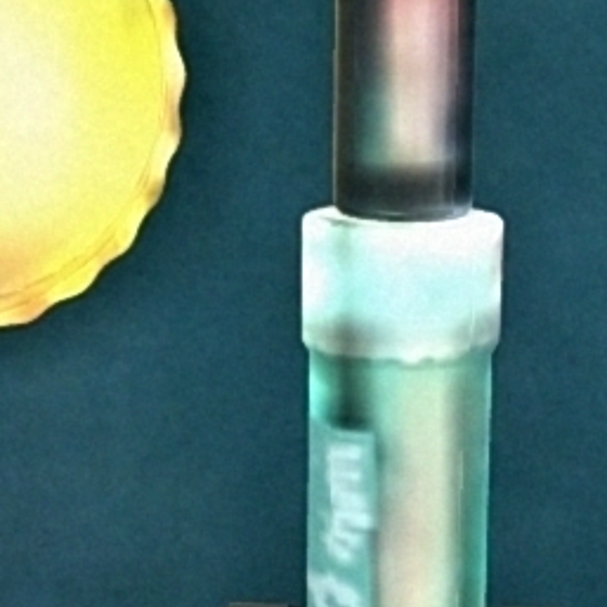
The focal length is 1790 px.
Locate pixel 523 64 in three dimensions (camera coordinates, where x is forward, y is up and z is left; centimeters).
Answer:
(18.2, 2.4, -2.2)

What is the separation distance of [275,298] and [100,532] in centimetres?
3.0

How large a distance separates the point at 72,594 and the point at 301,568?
0.079ft

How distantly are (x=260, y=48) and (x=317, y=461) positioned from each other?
53 millimetres

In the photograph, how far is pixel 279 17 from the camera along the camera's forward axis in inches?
7.03

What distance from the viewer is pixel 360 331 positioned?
0.136 metres

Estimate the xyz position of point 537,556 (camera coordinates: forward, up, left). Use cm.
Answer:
(19.2, -2.7, -2.5)

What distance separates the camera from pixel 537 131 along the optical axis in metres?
0.183

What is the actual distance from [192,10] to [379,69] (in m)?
0.047

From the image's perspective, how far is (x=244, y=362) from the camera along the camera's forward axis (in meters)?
0.185

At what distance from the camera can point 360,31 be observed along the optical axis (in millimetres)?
135

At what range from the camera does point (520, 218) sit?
0.607ft

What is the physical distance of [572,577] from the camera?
19.3 cm

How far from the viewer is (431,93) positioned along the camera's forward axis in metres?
0.135

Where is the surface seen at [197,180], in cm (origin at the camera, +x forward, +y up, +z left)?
(18.1, 1.2, 1.1)

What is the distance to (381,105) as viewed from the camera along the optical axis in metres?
0.135
